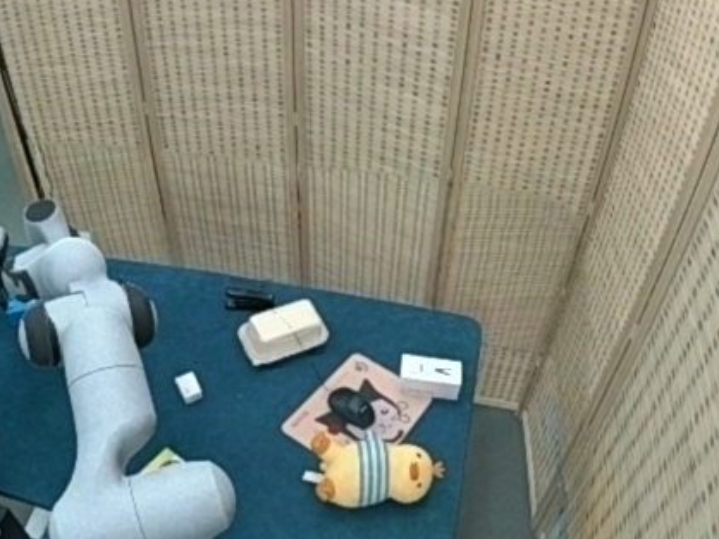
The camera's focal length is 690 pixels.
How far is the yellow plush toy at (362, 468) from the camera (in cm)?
129.9
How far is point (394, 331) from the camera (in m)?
1.572
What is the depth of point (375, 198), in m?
1.917
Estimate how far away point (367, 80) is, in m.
1.654
